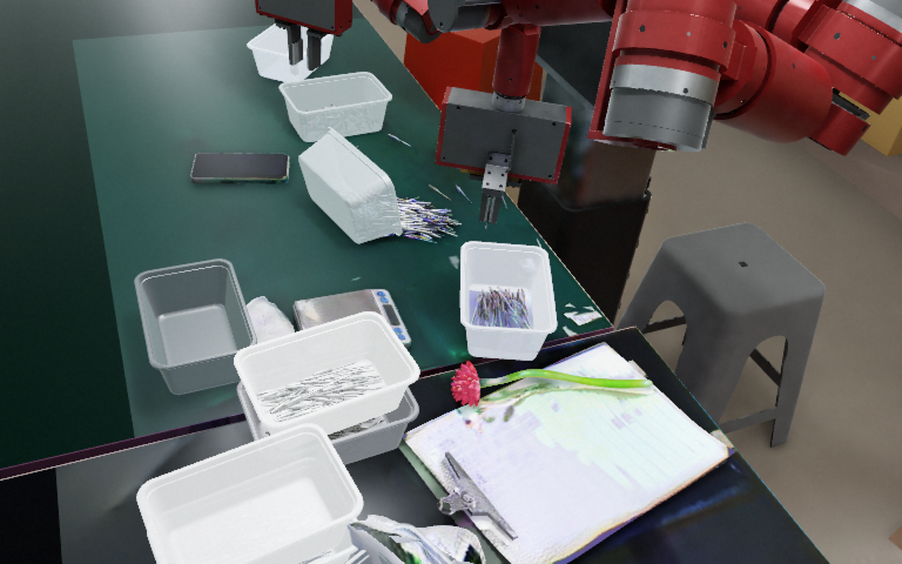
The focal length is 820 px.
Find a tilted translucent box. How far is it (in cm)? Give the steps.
Location: (330, 182)
Edges: (310, 147), (398, 236)
Size in the image = √((398 - 310)² + (236 - 147)²) = 125 px
True size ≈ 18.1 cm
Distance = focal length × true size / size in the image = 820 × 18.1 / 125 = 118.7 cm
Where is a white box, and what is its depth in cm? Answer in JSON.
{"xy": [305, 481], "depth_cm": 80.0}
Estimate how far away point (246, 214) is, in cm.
120.6
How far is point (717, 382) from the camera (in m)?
1.73
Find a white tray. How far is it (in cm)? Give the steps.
Location: (507, 342)
Edges: (460, 300), (554, 300)
Size in the image = 554 - 460 = 94 px
True size ≈ 11.7 cm
Distance = focal length × true size / size in the image = 820 × 11.7 / 94 = 102.1 cm
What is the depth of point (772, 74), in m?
0.68
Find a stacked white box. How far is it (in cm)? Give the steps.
Location: (310, 349)
Edges: (251, 401), (409, 353)
Size in the image = √((409 - 251)² + (401 - 353)²) = 165 px
True size ≈ 16.9 cm
Distance = focal length × true size / size in the image = 820 × 16.9 / 165 = 84.0 cm
